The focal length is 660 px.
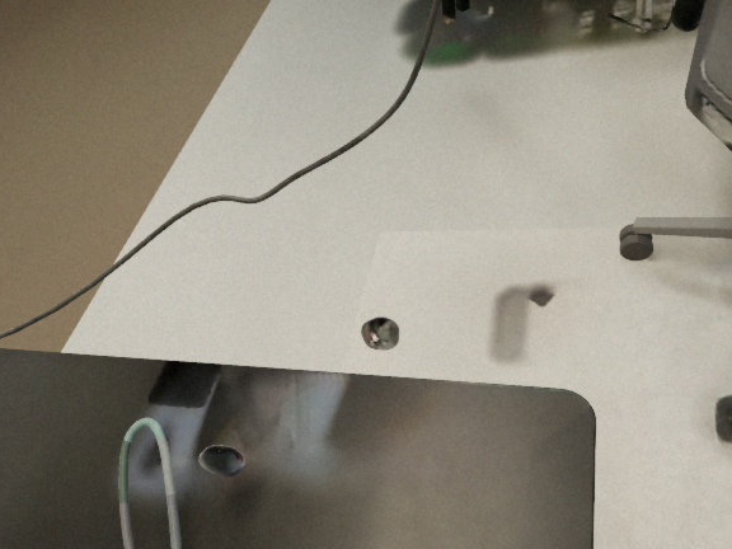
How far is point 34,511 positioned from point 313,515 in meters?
0.206

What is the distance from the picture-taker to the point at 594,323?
1.285 m

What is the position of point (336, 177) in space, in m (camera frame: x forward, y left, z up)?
(1.787, 0.082, 0.264)

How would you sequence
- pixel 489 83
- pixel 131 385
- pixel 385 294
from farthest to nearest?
pixel 489 83 → pixel 385 294 → pixel 131 385

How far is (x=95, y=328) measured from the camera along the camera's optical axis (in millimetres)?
1629

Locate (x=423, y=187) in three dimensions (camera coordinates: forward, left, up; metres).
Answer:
(1.669, -0.145, 0.220)

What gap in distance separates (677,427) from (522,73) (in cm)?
113.0

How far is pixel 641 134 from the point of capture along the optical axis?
1.599 m

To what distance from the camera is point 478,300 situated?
4.559ft

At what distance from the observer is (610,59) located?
182.3 cm

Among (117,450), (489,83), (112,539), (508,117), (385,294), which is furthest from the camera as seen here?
(489,83)

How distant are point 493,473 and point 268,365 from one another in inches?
41.97

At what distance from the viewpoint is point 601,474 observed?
1092 millimetres

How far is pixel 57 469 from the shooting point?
468 millimetres

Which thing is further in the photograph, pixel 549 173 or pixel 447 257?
pixel 549 173

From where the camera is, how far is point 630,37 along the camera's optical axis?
6.117ft

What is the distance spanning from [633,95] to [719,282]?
62.9 centimetres

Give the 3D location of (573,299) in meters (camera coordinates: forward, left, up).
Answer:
(1.333, -0.414, -0.049)

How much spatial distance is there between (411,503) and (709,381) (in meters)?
0.948

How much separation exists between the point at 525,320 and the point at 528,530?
991 mm

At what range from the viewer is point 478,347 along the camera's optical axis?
4.307 feet

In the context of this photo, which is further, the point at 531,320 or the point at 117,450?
the point at 531,320

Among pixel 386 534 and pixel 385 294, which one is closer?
pixel 386 534
